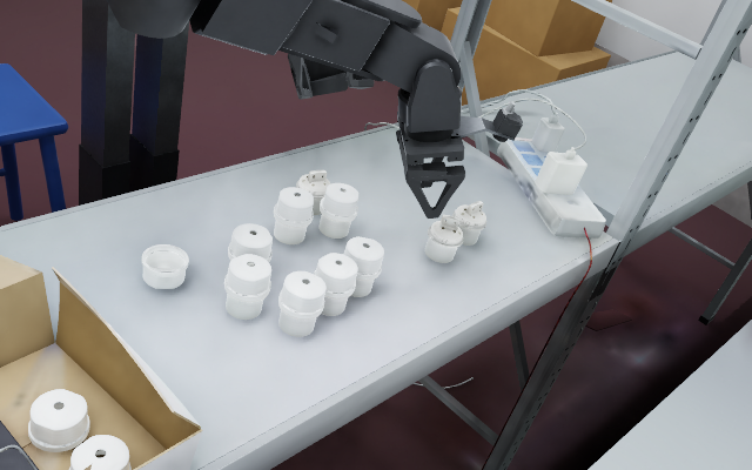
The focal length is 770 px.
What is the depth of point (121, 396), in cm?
71.2
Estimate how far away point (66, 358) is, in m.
0.744
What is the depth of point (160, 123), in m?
1.286
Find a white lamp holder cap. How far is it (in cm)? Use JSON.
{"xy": [255, 280], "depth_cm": 81.2}
